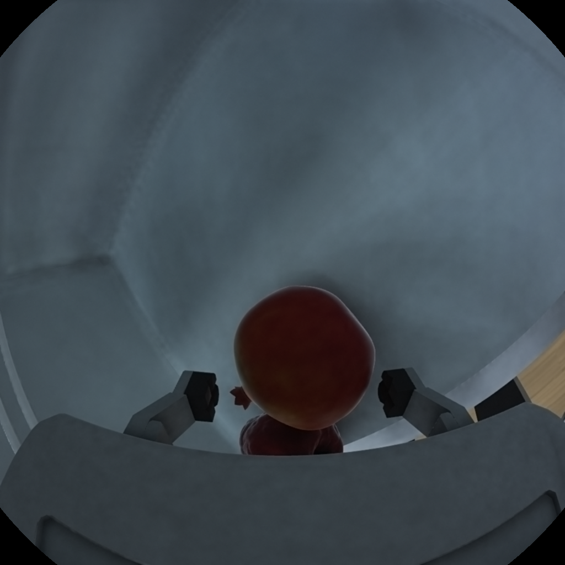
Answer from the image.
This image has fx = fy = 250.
[request] Which is nearer to us in this shot, the surface at 277,563 or the pomegranate at 284,336?
[reply] The surface at 277,563.
[request] For this image, determine the depth of the surface at 350,405. Answer in millimetres.
[reply] Approximately 96 mm.
[request] Distance of the surface at 343,344 from the lens, in millimetres?
[reply] Approximately 96 mm.
[request] I want to know how far the pomegranate at 284,336 is from the surface at 346,390. Answer in millimetres.
[reply] Approximately 34 mm.
[request] Depth estimate for the surface at 345,368, please. Answer in millimetres.
[reply] Approximately 93 mm.
[request] Which one is closer to the lens, the surface at 346,390 or the surface at 149,425, in this image?
[reply] The surface at 149,425.
[request] Estimate how far from the lens the surface at 411,422 is. Answer in millimetres.
[reply] Approximately 90 mm.
